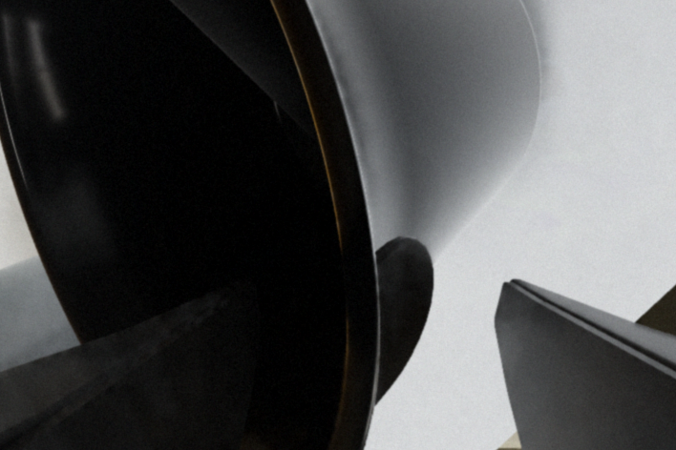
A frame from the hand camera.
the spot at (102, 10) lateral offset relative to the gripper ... left: 88 millimeters
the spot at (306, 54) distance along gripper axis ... 7 millimeters
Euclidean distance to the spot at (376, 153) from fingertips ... 27 millimeters
